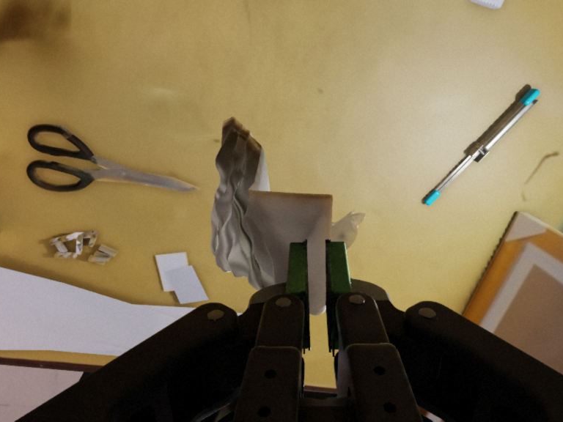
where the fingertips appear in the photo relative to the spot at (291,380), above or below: above
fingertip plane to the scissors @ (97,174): 26.6 centimeters
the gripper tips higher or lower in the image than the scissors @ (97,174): lower
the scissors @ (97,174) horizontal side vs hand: left
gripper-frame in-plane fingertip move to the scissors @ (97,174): 23.8 centimeters left / 4.1 centimeters down
